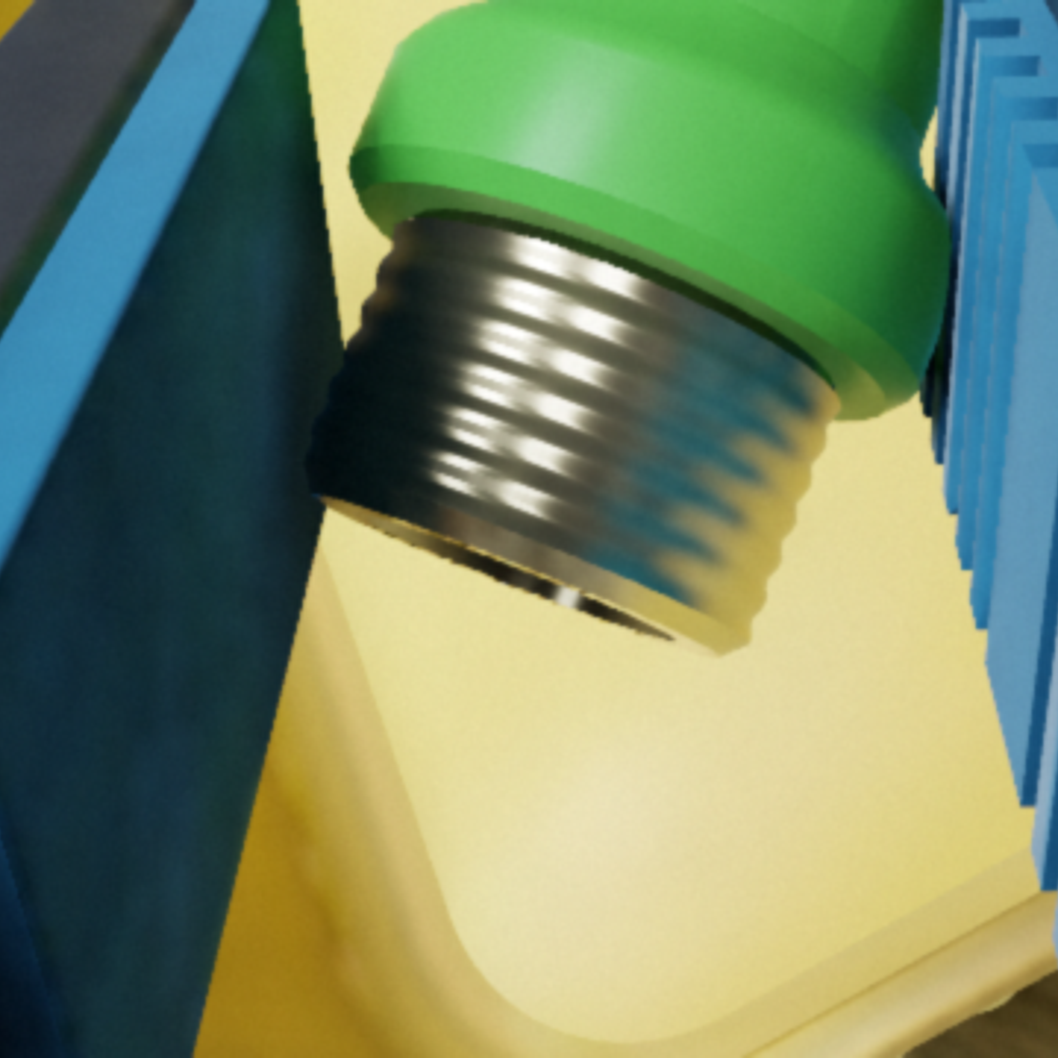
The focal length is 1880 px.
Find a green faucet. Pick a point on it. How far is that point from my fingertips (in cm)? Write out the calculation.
Where the fingertips would meet: at (629, 191), depth: about 8.3 cm
Green faucet: at (598, 342), depth: about 7.1 cm
Ahead = object depth - fingertip depth = 7.1 - 8.3 = -1.2 cm
Right of the fingertips: about -0.1 cm
Down from the fingertips: about 0.8 cm
Distance = sqrt(ahead^2 + right^2 + down^2) = sqrt((-1.2)^2 + (-0.1)^2 + 0.8^2) = 1.4 cm
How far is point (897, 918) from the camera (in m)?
0.214
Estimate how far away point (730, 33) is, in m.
0.073
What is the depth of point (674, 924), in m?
0.225
